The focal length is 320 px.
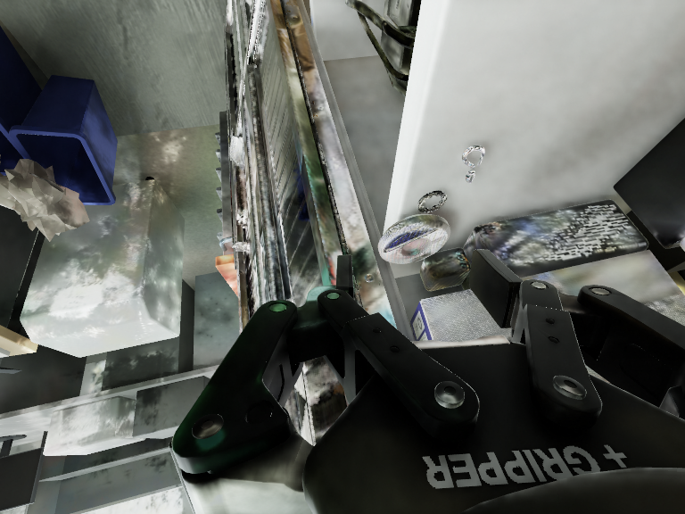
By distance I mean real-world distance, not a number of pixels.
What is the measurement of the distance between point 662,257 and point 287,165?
13.44 inches

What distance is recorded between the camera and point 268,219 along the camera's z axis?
1.381 feet

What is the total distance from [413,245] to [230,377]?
0.139m

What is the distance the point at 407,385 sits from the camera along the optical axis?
69mm

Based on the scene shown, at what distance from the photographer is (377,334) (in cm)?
8.7

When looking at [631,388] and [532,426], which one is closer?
[532,426]

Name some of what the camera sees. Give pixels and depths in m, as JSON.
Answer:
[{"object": "round disc", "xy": [404, 235], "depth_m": 0.175}, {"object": "cabinet door", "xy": [266, 192], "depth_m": 0.445}]

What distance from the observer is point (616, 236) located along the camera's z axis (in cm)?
19.0

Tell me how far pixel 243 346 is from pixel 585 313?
0.113 m

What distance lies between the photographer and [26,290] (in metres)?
1.508

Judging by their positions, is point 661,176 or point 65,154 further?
point 65,154

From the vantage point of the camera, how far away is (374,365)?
0.265 ft

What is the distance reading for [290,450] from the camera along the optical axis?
0.068 m

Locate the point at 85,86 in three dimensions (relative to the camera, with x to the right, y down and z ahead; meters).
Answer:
(-0.994, -0.665, 1.295)

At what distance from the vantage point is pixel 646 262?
0.185 metres

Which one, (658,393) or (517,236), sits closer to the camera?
(658,393)

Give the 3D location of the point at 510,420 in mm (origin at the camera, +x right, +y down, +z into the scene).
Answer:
(37, 36, 67)

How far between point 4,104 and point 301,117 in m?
1.387
